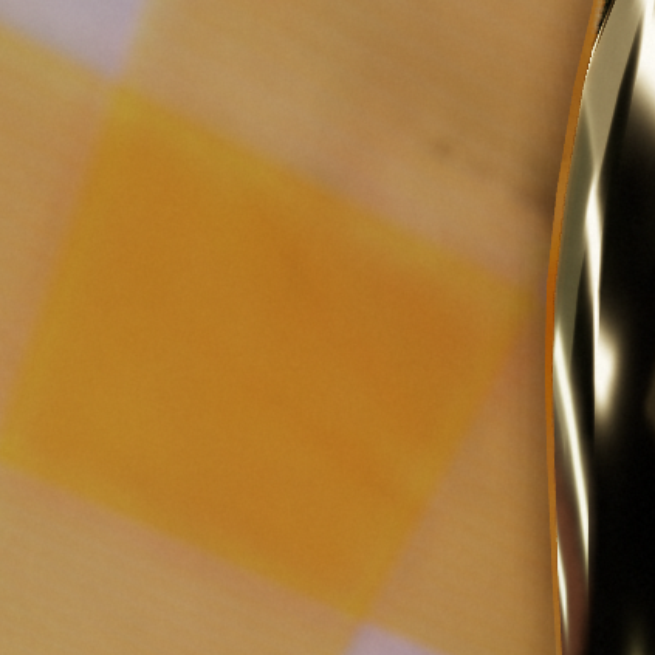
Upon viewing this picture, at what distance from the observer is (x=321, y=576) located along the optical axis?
0.204 feet

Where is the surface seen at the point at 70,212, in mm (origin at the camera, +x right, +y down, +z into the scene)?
(-15, -6, 57)

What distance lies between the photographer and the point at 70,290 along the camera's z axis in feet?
0.193

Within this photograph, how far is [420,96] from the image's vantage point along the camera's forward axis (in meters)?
0.053

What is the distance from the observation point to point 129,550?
2.50 inches

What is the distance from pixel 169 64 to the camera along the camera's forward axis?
0.177 ft

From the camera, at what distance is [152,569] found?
0.209 ft

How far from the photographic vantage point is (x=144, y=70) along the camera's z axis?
5.4cm

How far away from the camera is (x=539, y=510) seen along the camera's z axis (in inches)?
2.31

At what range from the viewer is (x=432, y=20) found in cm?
5.1
